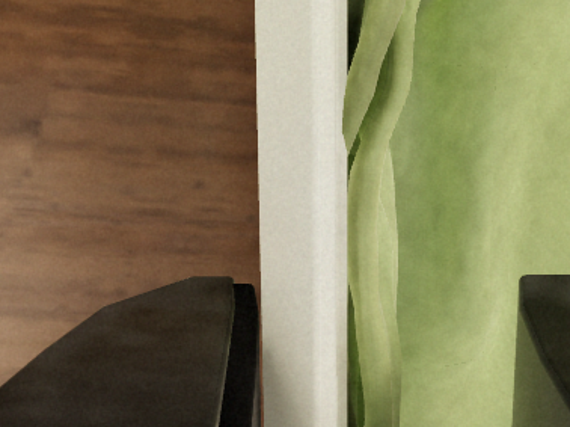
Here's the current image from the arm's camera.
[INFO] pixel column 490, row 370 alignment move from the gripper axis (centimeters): 1.7 right; 1.9 down
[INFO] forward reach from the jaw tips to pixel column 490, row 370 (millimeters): 47
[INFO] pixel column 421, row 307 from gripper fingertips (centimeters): 4.1
